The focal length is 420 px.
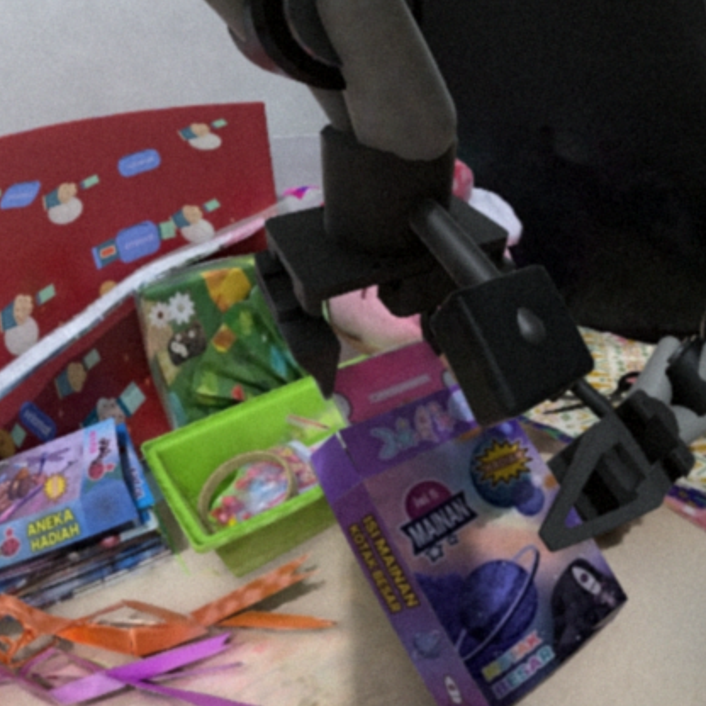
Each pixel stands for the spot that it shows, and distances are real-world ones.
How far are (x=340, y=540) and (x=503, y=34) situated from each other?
2.213ft

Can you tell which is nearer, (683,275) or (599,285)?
(683,275)

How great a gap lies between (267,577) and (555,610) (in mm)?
172

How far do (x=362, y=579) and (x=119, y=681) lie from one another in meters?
0.176

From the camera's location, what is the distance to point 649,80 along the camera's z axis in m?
0.354

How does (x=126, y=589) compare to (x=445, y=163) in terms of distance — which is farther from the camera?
(x=126, y=589)

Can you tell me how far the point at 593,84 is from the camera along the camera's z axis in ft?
1.351

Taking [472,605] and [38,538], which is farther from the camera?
[38,538]

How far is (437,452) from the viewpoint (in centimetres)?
21.5

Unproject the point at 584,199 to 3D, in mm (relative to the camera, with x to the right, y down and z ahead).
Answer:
(329, -207, 497)

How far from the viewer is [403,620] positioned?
17.8 cm

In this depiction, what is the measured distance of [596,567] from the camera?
0.185 meters

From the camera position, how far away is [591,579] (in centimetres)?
18.1

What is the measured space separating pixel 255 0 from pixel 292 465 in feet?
1.093

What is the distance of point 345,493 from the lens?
209mm

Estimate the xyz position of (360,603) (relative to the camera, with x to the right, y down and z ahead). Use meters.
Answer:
(0.006, 0.169, 0.248)

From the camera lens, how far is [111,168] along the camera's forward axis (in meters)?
0.310
